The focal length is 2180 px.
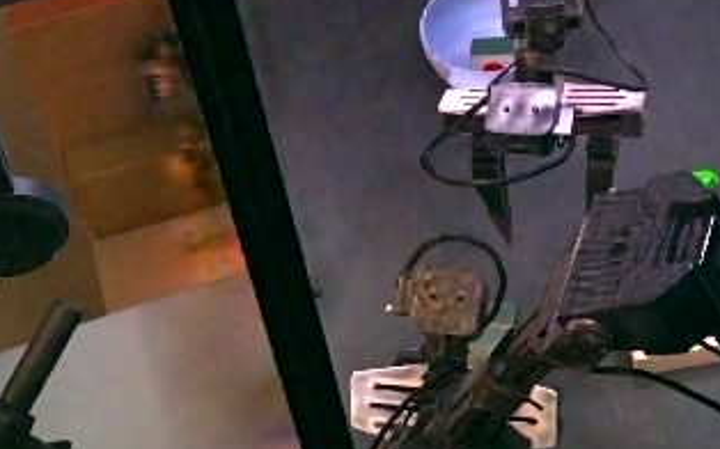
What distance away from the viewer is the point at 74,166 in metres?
2.280

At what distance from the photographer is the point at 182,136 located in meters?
2.283

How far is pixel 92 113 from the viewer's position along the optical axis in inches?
89.51

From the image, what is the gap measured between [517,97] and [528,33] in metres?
0.057

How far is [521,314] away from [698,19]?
0.342 metres

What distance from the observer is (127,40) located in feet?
7.246

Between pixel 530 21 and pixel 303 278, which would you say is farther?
pixel 530 21

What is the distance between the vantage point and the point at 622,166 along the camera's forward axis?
177.7 cm

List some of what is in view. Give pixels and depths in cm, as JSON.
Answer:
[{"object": "cardboard box", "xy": [104, 168], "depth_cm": 227.1}]

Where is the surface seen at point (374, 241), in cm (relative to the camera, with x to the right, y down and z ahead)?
(1.2, 1.4, 176.6)

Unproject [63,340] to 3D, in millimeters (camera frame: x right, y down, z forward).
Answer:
(-207, 81, 1541)

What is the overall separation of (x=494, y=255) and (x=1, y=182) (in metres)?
0.659

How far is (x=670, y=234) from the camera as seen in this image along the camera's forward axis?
3.810 ft

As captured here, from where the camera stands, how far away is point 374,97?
186.6cm

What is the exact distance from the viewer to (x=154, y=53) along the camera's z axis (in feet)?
7.322
